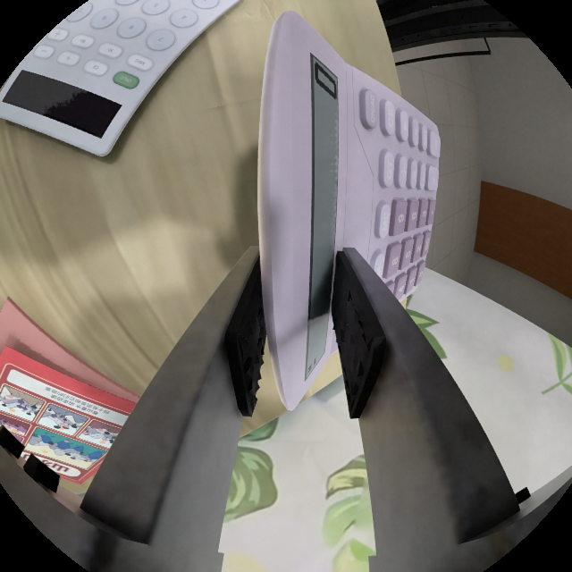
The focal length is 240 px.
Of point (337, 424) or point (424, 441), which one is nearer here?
point (424, 441)

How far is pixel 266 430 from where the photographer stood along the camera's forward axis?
0.268m

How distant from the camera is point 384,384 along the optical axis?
0.110ft

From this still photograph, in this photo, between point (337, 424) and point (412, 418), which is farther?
point (337, 424)

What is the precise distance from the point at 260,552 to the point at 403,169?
336 millimetres

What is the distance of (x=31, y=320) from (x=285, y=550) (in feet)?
0.962

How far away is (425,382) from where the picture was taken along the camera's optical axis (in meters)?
0.025

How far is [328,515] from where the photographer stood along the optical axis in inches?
6.36

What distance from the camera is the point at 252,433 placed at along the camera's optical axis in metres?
0.267

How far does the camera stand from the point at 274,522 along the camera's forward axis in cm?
16.4

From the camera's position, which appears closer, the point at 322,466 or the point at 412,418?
the point at 412,418

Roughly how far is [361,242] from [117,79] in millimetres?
137

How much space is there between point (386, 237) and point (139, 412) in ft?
0.352

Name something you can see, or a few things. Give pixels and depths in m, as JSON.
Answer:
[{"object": "light purple calculator", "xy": [320, 156], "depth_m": 0.050}]

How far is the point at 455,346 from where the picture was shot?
0.280 m

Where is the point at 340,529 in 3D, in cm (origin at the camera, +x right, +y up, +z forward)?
(5.4, -24.2, 14.5)

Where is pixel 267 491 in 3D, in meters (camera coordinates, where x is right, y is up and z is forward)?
(-0.020, -0.229, 0.198)

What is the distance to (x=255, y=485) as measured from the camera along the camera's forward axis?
0.206 metres
